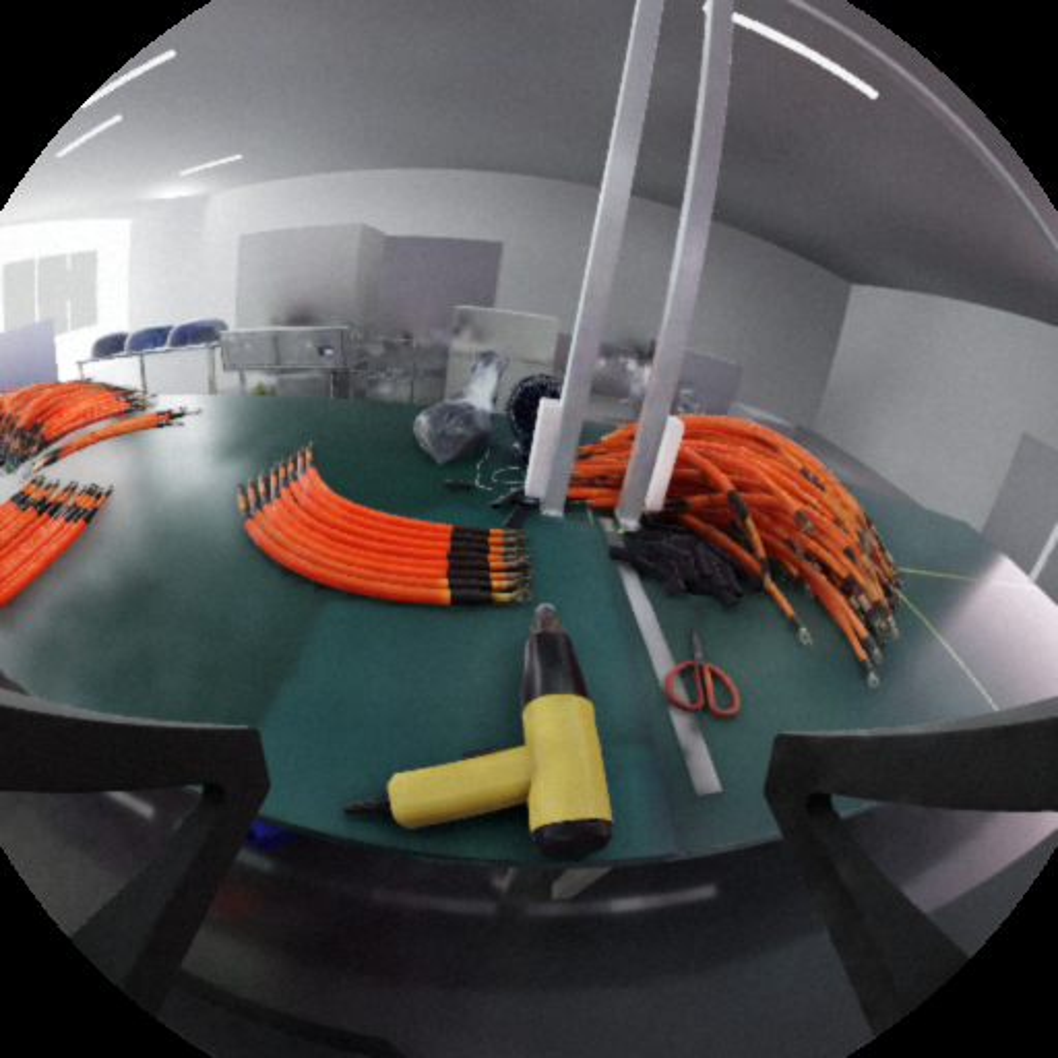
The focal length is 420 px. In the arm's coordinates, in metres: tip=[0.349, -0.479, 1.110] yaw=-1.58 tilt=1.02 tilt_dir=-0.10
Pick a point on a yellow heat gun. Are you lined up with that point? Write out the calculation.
Yellow heat gun: pixel (571, 790)
Where the gripper would land if lowered vertically: (457, 952)
Offset right in the picture: about 0.067 m
Offset up in the picture: about 0.102 m
Picture right, in the arm's axes = (cos(yaw), sin(yaw)) = (cos(-1.58), sin(-1.58)) = (-0.009, -1.000)
Picture up, in the arm's axes = (-sin(yaw), cos(yaw)) = (1.000, -0.009)
Move = offset right * picture right + offset up * picture up = 0.067 * (-0.009, -1.000) + 0.102 * (1.000, -0.009) = (0.101, -0.068) m
New position = tip + move = (0.349, -0.479) + (0.101, -0.068) = (0.450, -0.547) m
Length of the move = sqrt(0.101^2 + (-0.068)^2) = 0.122 m
Lined up (within 0.02 m)? 0.122 >= 0.02, so no
